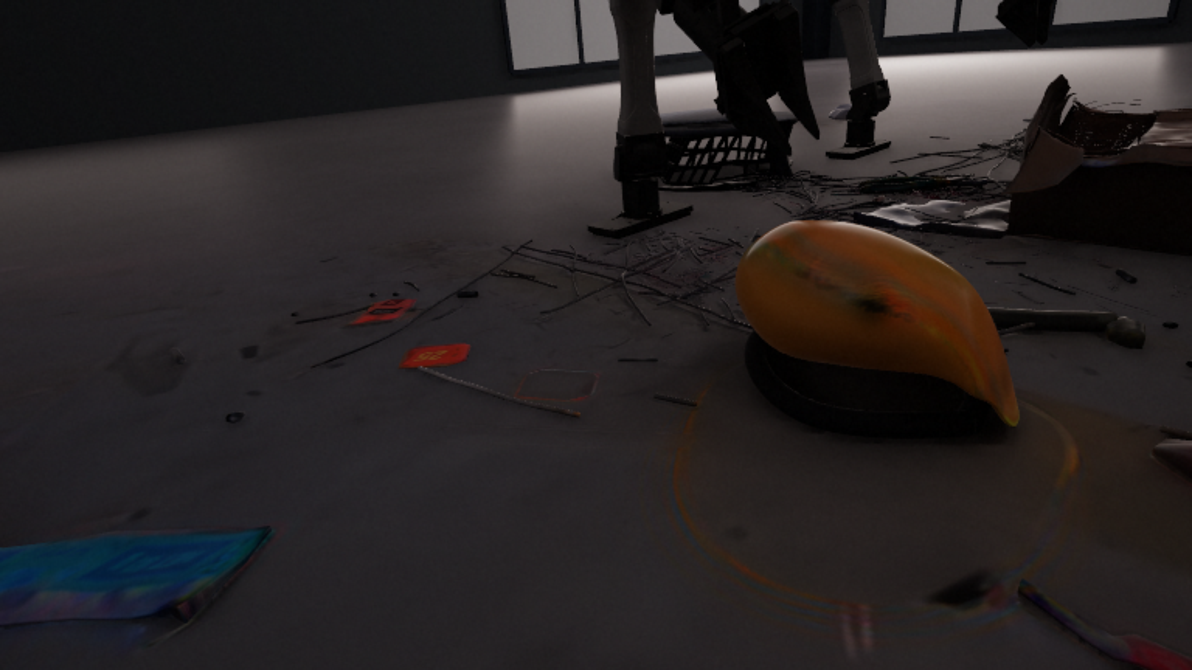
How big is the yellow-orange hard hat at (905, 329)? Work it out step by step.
True size ≈ 17.2 cm
Edge pixels: (754, 329), (997, 329)
Apparent size = 997 − 754 = 243 px
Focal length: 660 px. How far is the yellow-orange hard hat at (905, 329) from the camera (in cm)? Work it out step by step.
Distance = focal length × true size ÷ apparent size = 660 × 17.2 ÷ 243 = 46.7 cm
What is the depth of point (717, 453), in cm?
49.0
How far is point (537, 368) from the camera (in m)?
0.650
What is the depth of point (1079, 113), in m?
1.021
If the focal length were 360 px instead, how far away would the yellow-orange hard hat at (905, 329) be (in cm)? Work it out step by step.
Distance = focal length × true size ÷ apparent size = 360 × 17.2 ÷ 243 = 25.5 cm
